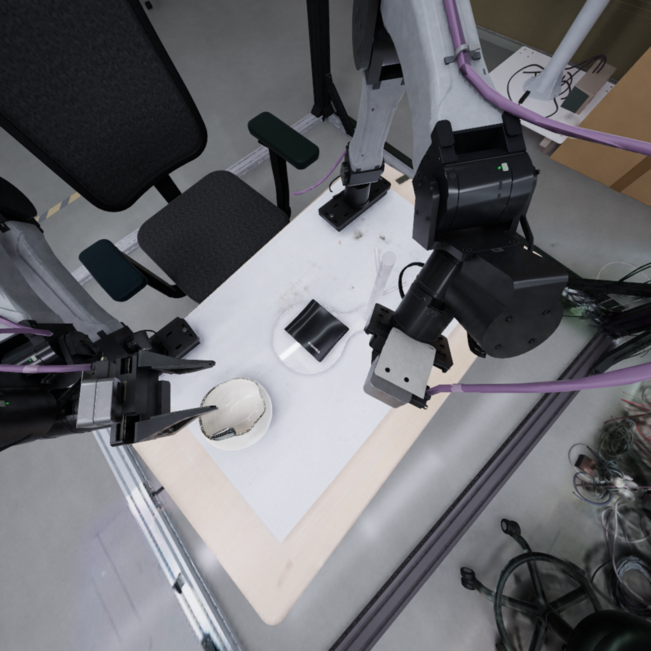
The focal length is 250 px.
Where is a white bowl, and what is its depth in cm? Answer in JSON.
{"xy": [244, 425], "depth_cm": 53.6}
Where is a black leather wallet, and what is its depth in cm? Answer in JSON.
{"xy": [315, 328], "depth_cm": 57.0}
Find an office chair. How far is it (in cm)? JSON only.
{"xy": [108, 105], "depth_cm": 74.3}
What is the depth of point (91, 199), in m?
0.798
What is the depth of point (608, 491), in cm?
99.2
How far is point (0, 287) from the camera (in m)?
0.300
